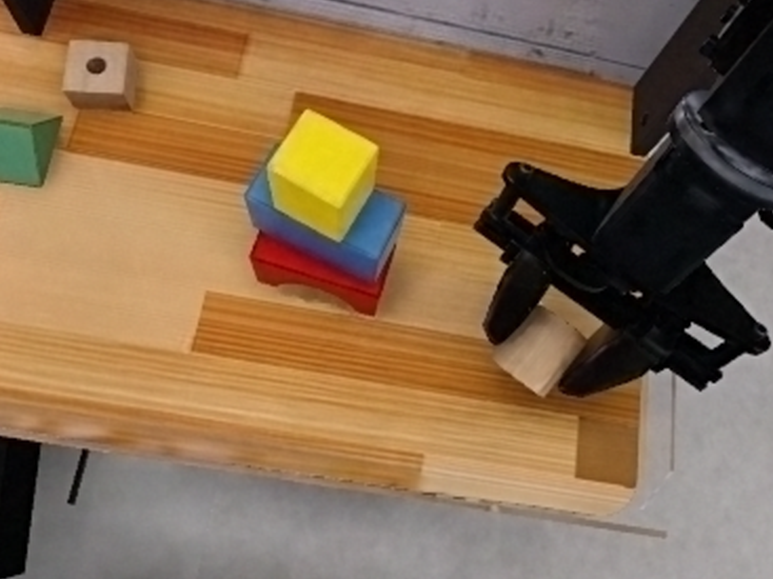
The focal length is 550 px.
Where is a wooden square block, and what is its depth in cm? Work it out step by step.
Location: (102, 81)
Endpoints: (98, 109), (102, 42)
Size in the image = √((102 - 98)² + (109 - 42)²) = 67 px
Real size ≈ 3.3 cm
Depth = focal length · real size / size in the image = 550 · 3.3 / 67 = 27.1 cm
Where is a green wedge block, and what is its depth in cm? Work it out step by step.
Location: (5, 152)
Endpoints: (5, 182), (16, 109)
Size in the image = √((16 - 5)² + (182 - 109)²) = 74 px
Real size ≈ 3.6 cm
Depth = focal length · real size / size in the image = 550 · 3.6 / 74 = 26.8 cm
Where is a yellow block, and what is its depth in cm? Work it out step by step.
Location: (321, 188)
Endpoints: (297, 220), (346, 128)
Size in the image = √((346 - 297)² + (220 - 128)²) = 104 px
Real size ≈ 3.8 cm
Depth = focal length · real size / size in the image = 550 · 3.8 / 104 = 20.1 cm
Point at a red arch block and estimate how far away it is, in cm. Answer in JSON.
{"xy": [291, 268], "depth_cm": 24.3}
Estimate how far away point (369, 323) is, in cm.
27.2
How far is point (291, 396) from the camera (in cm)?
26.0
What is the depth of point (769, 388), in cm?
87.8
